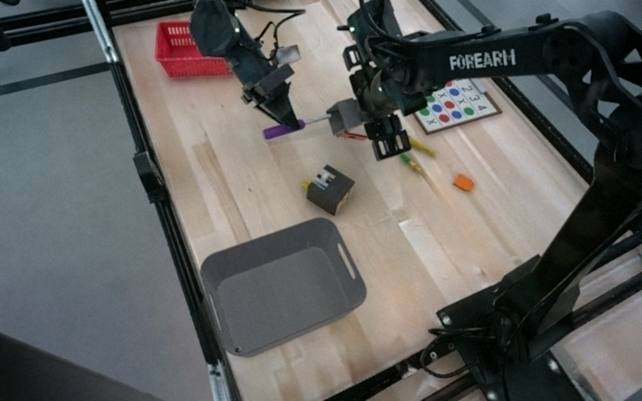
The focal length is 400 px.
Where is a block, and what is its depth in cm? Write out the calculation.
Pixel: (323, 198)
Edges: (318, 207), (341, 173)
Apparent span = √((341 - 318)² + (207 - 173)²) = 41 px
Physical span ≈ 6.8 cm
Depth = focal length × physical span / apparent span = 400 × 6.8 / 41 = 66.3 cm
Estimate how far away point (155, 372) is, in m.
1.268
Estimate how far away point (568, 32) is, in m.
0.286
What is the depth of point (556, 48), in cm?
29.8
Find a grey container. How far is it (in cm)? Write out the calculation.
Pixel: (274, 310)
Edges: (211, 312), (354, 262)
Apparent span = √((354 - 211)² + (312 - 262)²) = 151 px
Physical span ≈ 20.1 cm
Depth = focal length × physical span / apparent span = 400 × 20.1 / 151 = 53.2 cm
